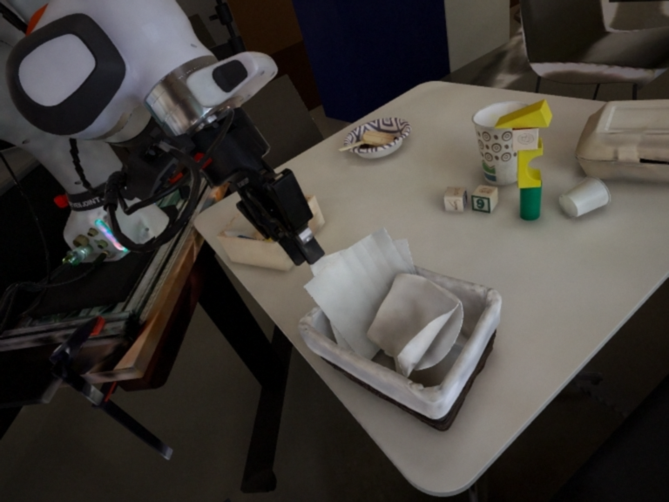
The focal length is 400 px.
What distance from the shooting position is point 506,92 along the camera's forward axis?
93.1 cm

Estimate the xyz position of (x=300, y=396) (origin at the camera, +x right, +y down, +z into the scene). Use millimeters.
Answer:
(-114, 484, 1320)

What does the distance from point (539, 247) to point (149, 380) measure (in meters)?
0.649

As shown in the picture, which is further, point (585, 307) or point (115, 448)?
point (115, 448)

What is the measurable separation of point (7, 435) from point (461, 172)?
190.9 centimetres

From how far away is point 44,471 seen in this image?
1370 mm

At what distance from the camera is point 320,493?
1079 mm

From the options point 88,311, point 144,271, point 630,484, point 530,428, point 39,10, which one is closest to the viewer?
point 39,10

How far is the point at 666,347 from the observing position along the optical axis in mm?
1122

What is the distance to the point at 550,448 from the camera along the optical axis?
1.012 metres

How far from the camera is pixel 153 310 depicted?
0.718 m

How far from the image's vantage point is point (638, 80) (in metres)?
1.325

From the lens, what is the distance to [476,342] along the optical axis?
0.370m

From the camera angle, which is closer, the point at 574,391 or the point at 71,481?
the point at 574,391

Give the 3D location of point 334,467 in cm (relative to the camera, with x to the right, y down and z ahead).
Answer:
(0.1, 60.9, 112.0)

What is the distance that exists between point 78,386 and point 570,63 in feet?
6.325

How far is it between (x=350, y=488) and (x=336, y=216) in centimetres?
77.3
